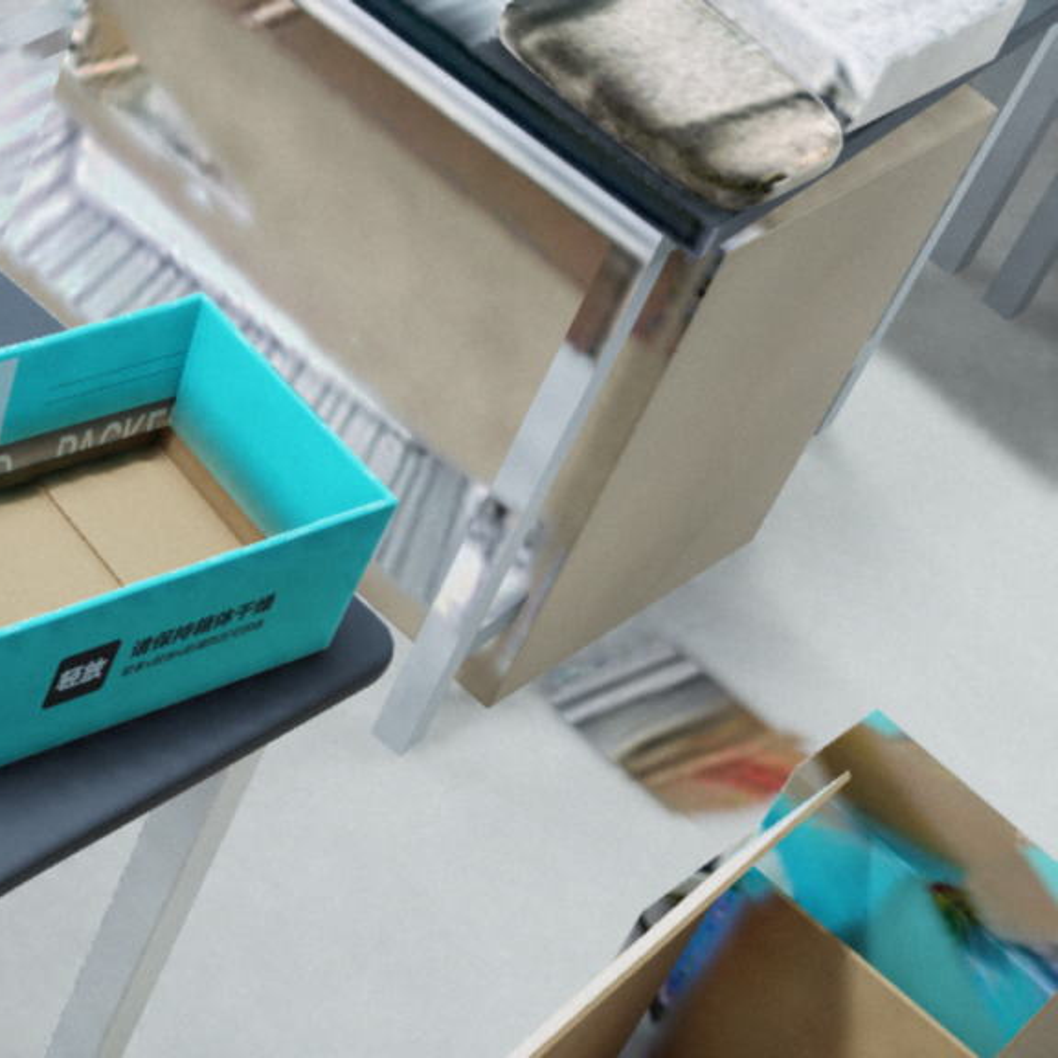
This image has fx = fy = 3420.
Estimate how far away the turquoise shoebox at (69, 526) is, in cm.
226.3
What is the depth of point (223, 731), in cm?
229.2
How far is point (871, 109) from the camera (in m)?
3.129
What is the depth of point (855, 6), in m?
3.127
